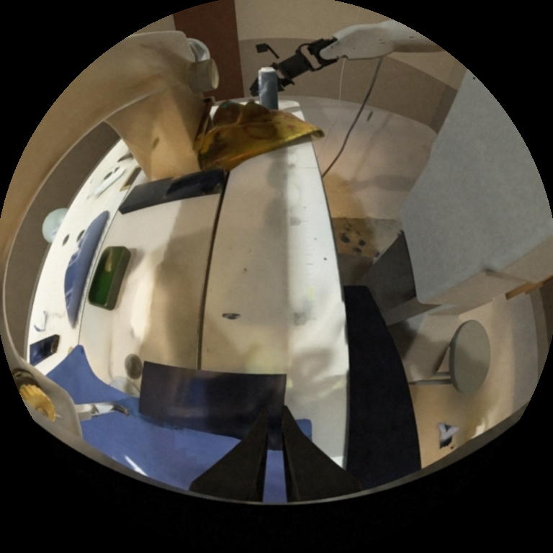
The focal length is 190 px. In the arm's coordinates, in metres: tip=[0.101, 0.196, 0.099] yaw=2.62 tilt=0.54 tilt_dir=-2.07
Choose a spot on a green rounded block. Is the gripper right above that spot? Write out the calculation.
Green rounded block: pixel (106, 282)
Spot straight below the gripper: (275, 402)
Error right in the picture ≈ -0.183 m
Error up in the picture ≈ 0.094 m
Picture right, in the arm's axes = (cos(yaw), sin(yaw)) = (cos(2.62), sin(2.62)) = (-0.867, 0.498)
Picture up, in the arm's axes = (-sin(yaw), cos(yaw)) = (-0.498, -0.867)
Move = error right · picture right + error up · picture up = -0.183 · (-0.867, 0.498) + 0.094 · (-0.498, -0.867) = (0.112, -0.173) m
Goal = tip + move = (0.101, 0.196) + (0.112, -0.173) = (0.213, 0.023) m
Distance to move = √(0.112² + (-0.173)²) = 0.206 m
Lined up (within 0.02 m)? 0.206 ≥ 0.02, so no
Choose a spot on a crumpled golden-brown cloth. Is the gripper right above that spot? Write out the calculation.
Crumpled golden-brown cloth: pixel (253, 135)
Spot straight below the gripper: (275, 402)
Error right in the picture ≈ -0.030 m
Error up in the picture ≈ 0.308 m
Picture right, in the arm's axes = (cos(yaw), sin(yaw)) = (cos(2.62), sin(2.62)) = (-0.867, 0.498)
Picture up, in the arm's axes = (-sin(yaw), cos(yaw)) = (-0.498, -0.867)
Move = error right · picture right + error up · picture up = -0.030 · (-0.867, 0.498) + 0.308 · (-0.498, -0.867) = (-0.127, -0.282) m
Goal = tip + move = (0.101, 0.196) + (-0.127, -0.282) = (-0.026, -0.086) m
Distance to move = √((-0.127)² + (-0.282)²) = 0.309 m
Lined up (within 0.02 m)? 0.309 ≥ 0.02, so no
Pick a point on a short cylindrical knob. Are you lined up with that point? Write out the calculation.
Short cylindrical knob: pixel (196, 75)
Spot straight below the gripper: (275, 402)
Error right in the picture ≈ -0.094 m
Error up in the picture ≈ 0.315 m
Picture right, in the arm's axes = (cos(yaw), sin(yaw)) = (cos(2.62), sin(2.62)) = (-0.867, 0.498)
Picture up, in the arm's axes = (-sin(yaw), cos(yaw)) = (-0.498, -0.867)
Move = error right · picture right + error up · picture up = -0.094 · (-0.867, 0.498) + 0.315 · (-0.498, -0.867) = (-0.075, -0.320) m
Goal = tip + move = (0.101, 0.196) + (-0.075, -0.320) = (0.026, -0.124) m
Distance to move = √((-0.075)² + (-0.320)²) = 0.329 m
Lined up (within 0.02 m)? 0.329 ≥ 0.02, so no
